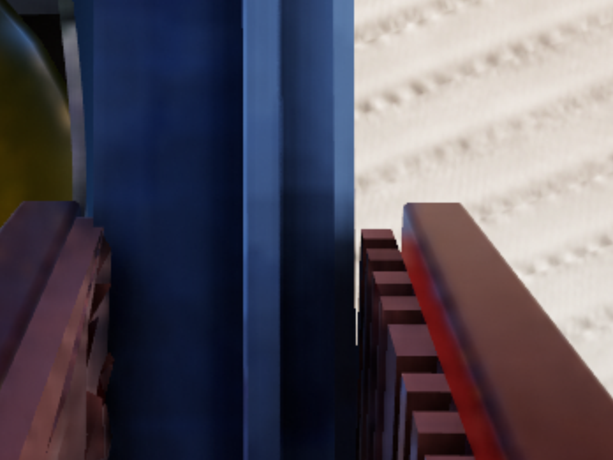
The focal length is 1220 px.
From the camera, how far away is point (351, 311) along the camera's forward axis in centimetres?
8.2

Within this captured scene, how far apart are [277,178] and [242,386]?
0.015 metres

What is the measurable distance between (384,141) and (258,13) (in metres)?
0.137

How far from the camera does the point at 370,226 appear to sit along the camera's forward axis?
20.4 centimetres

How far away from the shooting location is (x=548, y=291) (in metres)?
0.205

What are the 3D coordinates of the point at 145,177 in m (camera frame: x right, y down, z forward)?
(-0.010, -0.003, 0.077)

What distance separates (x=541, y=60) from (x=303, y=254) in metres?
0.136

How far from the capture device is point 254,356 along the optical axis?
68mm

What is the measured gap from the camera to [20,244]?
0.071m

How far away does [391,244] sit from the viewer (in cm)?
7.7

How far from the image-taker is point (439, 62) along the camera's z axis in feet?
0.677

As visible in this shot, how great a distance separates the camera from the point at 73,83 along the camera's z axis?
3.30 inches

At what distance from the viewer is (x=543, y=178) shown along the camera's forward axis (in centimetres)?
20.6

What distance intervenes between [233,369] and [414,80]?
136 millimetres

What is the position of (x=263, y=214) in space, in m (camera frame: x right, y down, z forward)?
(-0.002, -0.001, 0.068)

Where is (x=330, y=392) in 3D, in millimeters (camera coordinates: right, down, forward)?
(2, 11, 80)
